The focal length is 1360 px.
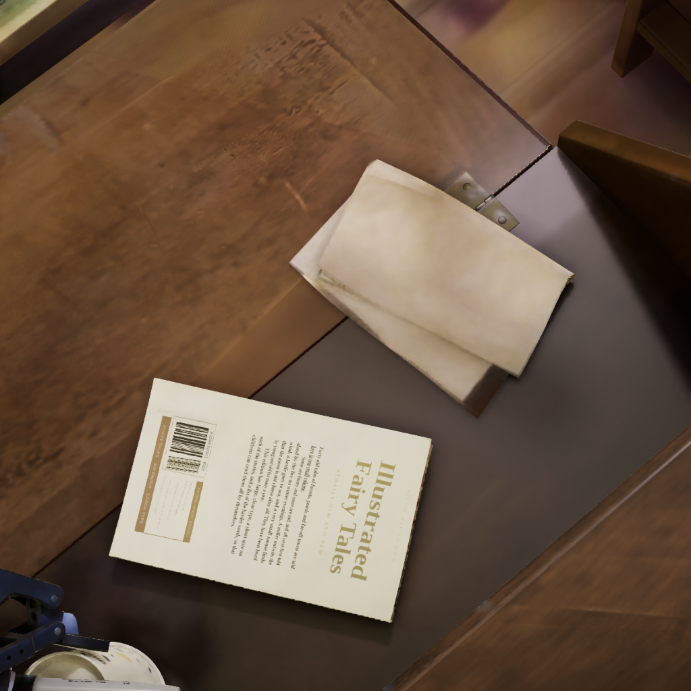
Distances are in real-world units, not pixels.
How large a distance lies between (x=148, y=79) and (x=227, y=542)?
39.6cm

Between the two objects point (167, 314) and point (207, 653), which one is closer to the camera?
point (207, 653)

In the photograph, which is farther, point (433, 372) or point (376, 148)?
point (376, 148)

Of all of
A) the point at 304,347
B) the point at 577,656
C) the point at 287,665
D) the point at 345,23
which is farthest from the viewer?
the point at 345,23

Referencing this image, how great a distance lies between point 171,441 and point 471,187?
0.954 feet

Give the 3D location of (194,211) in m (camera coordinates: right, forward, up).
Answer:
(-0.116, 1.047, 0.103)

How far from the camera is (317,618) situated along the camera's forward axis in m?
0.935

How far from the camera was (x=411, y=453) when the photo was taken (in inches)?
36.73

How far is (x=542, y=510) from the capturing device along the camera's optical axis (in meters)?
0.943

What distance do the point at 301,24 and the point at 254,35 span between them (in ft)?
0.128

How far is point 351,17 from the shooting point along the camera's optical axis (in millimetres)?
1088

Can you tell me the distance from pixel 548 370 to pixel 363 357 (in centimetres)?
13.2

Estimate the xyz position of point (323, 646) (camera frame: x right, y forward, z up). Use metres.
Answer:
(-0.015, 0.930, -0.206)

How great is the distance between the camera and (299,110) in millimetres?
1065

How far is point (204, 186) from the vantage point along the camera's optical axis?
1054 mm

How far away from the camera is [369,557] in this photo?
0.923 metres

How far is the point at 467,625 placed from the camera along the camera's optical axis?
680 mm

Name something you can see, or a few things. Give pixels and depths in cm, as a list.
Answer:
- beige paper (451, 303): 98.5 cm
